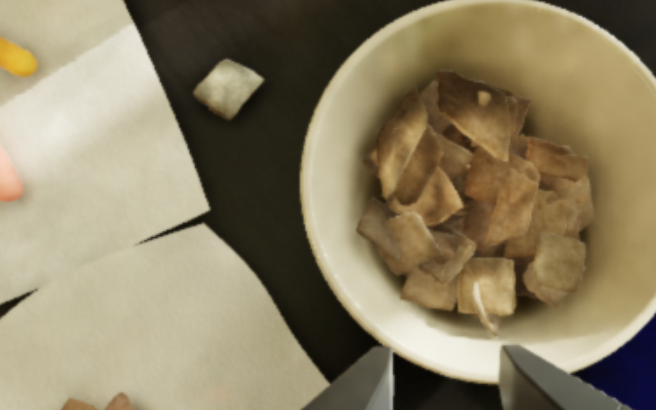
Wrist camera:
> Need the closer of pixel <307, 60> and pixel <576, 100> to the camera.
Pixel <576, 100>
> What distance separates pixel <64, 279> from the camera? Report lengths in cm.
20.8 cm
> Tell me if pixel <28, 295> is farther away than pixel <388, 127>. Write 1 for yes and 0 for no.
1
